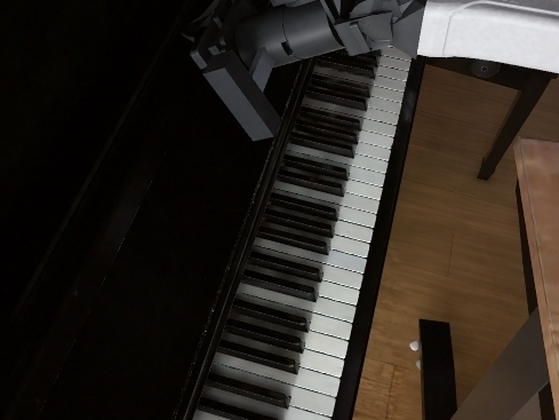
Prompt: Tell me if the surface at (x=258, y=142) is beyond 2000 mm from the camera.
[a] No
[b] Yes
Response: [a] No

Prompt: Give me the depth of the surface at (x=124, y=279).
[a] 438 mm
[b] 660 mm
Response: [b] 660 mm

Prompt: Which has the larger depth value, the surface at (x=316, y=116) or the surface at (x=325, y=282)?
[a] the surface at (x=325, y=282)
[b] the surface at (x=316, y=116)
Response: [b] the surface at (x=316, y=116)

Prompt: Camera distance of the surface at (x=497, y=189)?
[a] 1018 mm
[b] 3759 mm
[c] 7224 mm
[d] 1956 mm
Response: [d] 1956 mm

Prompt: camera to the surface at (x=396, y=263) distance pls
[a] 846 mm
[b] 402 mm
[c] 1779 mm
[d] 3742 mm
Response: [c] 1779 mm

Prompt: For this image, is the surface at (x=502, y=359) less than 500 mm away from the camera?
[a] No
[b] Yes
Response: [a] No

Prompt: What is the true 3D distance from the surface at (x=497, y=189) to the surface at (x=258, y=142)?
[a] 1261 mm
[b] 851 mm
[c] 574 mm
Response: [a] 1261 mm

